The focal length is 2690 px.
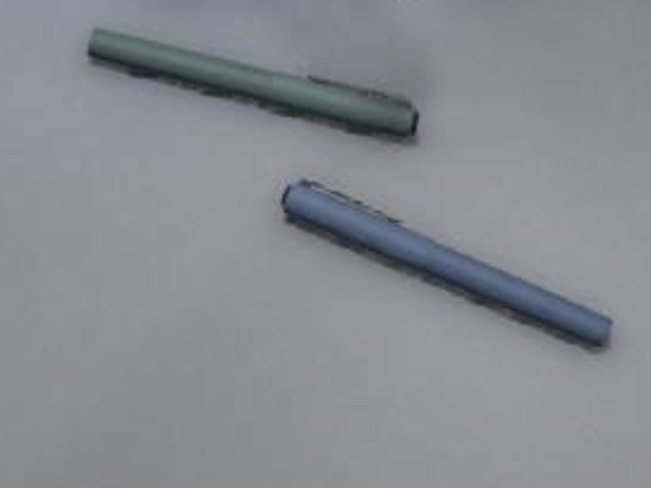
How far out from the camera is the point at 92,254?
3.451 feet

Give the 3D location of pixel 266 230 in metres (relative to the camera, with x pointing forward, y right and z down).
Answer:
(1.073, -0.023, -0.005)

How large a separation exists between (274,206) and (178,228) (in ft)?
0.135

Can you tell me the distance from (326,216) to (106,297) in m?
0.094

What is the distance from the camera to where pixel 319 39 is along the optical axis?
44.97 inches

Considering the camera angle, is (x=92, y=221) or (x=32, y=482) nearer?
(x=32, y=482)

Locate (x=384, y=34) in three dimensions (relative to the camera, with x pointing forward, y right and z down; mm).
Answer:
(1150, 25, -89)

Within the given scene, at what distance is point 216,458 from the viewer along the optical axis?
1001mm

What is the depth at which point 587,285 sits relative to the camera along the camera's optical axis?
1.079 m

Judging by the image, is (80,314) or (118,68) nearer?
(80,314)

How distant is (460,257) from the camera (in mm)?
1061

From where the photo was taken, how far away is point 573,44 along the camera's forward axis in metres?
1.163

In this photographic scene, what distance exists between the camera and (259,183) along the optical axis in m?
1.088

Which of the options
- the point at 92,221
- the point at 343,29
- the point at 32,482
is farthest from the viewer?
the point at 343,29

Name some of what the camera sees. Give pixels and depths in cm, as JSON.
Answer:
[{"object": "blue pen", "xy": [566, 314], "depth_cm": 105.2}, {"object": "dark green pen", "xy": [106, 44], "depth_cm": 110.6}]

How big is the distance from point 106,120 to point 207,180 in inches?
1.96

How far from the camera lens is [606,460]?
102.7 centimetres

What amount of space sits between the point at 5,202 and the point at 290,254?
11.5cm
